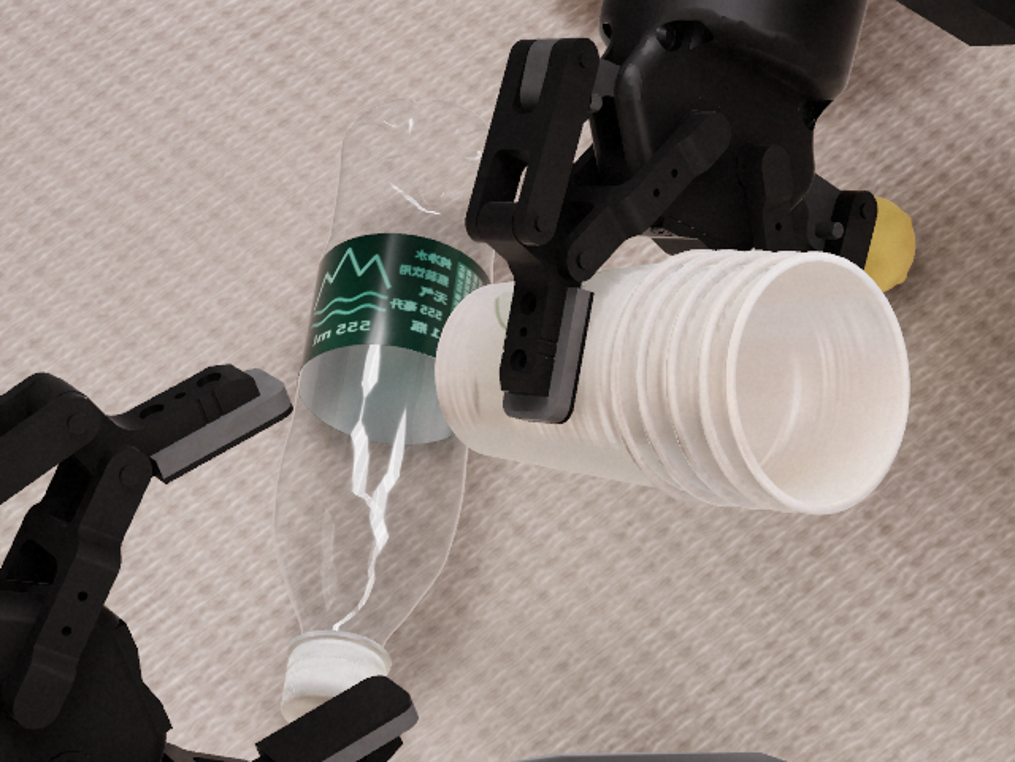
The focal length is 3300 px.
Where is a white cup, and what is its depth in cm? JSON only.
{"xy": [820, 318], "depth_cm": 92.8}
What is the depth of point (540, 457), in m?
0.952
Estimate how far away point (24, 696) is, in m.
0.767
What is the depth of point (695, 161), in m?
0.929
